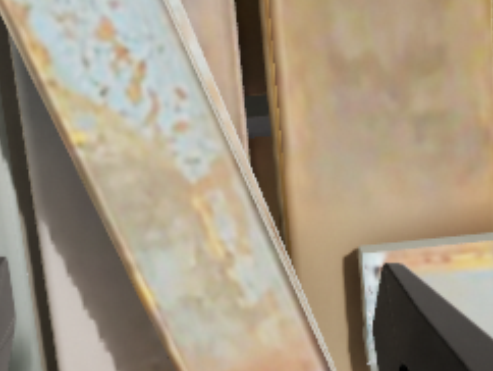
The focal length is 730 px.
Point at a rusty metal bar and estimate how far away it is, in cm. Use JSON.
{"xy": [249, 355], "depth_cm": 21.6}
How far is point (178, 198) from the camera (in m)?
0.208
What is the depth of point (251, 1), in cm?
26.4
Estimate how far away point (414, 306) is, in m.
0.094
